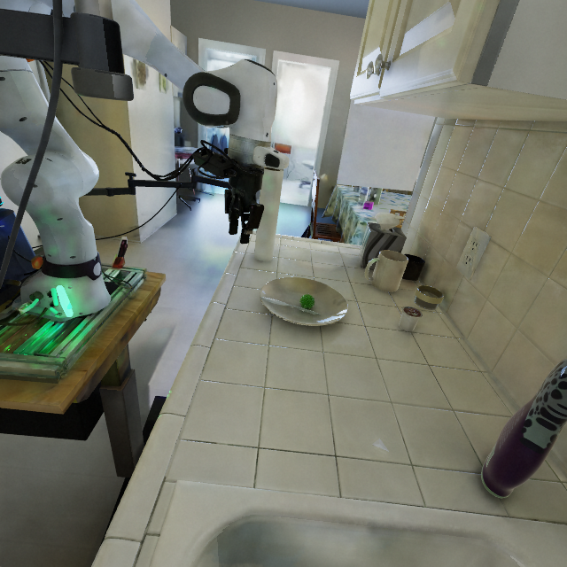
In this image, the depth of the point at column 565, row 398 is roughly 337 mm.
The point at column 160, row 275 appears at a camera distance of 1132 mm.
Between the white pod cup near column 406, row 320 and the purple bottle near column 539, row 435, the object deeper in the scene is the white pod cup.
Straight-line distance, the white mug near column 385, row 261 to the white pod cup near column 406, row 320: 208 mm.
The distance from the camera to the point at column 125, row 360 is 967 mm.
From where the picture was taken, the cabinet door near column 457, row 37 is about 344 mm away.
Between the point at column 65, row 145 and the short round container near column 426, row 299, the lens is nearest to the point at column 65, row 145.
